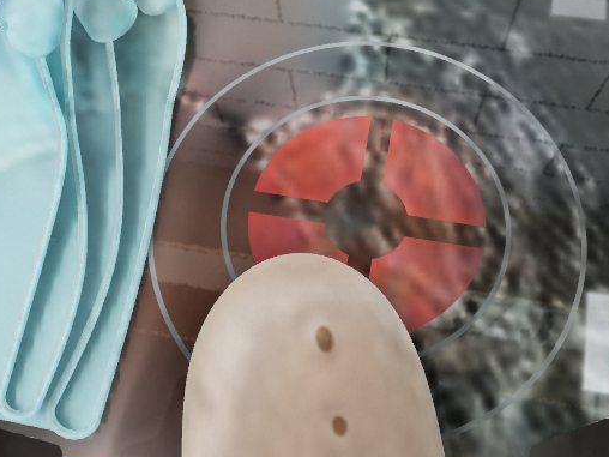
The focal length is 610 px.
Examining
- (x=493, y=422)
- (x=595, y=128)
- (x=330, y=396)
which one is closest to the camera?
(x=330, y=396)

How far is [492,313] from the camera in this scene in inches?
4.72

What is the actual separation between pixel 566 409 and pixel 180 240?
0.083 meters

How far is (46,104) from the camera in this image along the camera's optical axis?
0.378ft

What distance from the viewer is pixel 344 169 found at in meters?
0.133

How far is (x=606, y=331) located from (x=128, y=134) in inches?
4.25

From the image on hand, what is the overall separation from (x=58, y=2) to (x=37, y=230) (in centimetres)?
4.1

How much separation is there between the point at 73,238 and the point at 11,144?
21mm

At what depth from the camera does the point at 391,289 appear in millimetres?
123

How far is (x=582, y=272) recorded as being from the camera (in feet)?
0.399

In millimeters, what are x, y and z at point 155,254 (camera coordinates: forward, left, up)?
(128, 31, -6)

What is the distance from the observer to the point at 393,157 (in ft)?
0.438

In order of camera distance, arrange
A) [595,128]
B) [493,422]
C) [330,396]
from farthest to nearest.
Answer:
1. [595,128]
2. [493,422]
3. [330,396]

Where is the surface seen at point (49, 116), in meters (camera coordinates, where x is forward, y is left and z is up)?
(0.115, 0.047, 0.021)

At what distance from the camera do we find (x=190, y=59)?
0.479 ft

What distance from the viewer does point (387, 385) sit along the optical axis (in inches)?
3.40

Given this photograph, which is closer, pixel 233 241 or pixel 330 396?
pixel 330 396

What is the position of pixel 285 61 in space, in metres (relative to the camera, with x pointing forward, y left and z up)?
(0.144, 0.004, 0.039)

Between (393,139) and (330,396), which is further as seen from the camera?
(393,139)

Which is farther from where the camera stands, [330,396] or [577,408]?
[577,408]

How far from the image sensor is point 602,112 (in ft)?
0.442
